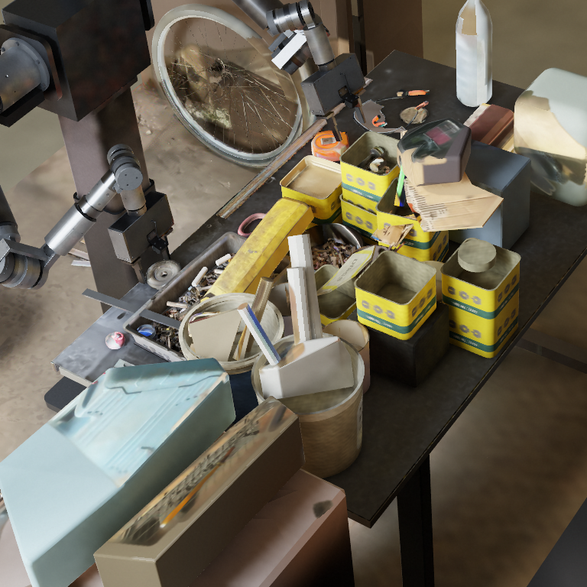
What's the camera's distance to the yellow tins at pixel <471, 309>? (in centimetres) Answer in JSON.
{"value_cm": 281}
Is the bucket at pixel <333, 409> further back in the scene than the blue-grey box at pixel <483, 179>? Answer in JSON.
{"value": false}
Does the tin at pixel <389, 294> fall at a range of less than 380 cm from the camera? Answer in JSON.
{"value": true}
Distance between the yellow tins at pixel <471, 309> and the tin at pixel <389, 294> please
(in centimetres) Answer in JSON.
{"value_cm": 17}
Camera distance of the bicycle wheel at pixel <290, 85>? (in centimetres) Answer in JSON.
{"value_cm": 444}
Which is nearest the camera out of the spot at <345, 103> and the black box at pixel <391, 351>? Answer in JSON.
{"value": "black box at pixel <391, 351>"}
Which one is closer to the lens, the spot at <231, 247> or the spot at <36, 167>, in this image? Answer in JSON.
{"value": "spot at <231, 247>"}
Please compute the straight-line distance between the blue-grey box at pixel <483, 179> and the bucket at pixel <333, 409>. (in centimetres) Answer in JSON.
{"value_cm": 72}
